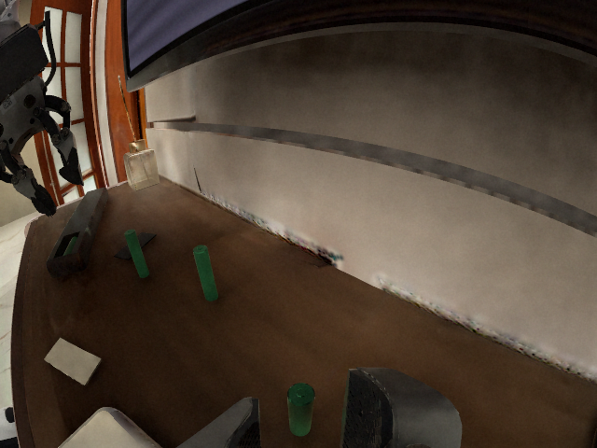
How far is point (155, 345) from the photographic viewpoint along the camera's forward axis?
0.460ft

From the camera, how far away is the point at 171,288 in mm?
190

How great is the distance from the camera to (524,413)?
0.08 m

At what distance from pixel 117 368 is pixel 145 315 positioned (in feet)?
0.16

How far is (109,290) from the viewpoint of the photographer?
0.591 ft

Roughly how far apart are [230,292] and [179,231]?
12.2 cm

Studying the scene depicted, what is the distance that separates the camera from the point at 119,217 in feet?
1.00

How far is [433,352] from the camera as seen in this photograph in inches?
5.41

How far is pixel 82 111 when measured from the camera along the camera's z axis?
47.04 inches

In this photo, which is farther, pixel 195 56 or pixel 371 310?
pixel 371 310

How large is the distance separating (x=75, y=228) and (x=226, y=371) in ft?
0.87

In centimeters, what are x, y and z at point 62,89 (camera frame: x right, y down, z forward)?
(-139.5, -79.5, 94.3)

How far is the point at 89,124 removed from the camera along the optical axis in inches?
50.46

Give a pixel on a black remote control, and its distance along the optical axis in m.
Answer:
(90, 204), 0.300 m

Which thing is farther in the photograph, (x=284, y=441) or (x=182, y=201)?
(x=182, y=201)

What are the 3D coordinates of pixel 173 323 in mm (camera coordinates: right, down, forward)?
(-87, 69, 159)

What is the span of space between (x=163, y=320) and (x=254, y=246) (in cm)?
11.3

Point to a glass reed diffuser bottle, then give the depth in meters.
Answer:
(146, 163), 0.389 meters
